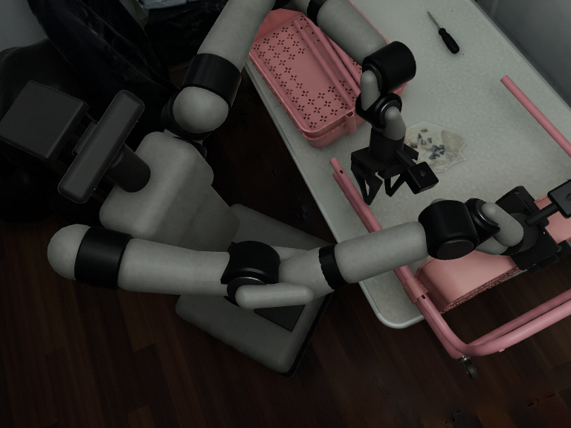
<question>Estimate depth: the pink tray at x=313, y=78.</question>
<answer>122.9 centimeters</answer>
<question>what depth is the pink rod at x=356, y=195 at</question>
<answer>93.1 centimeters</answer>
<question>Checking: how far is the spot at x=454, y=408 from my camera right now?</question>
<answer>155.0 centimeters</answer>
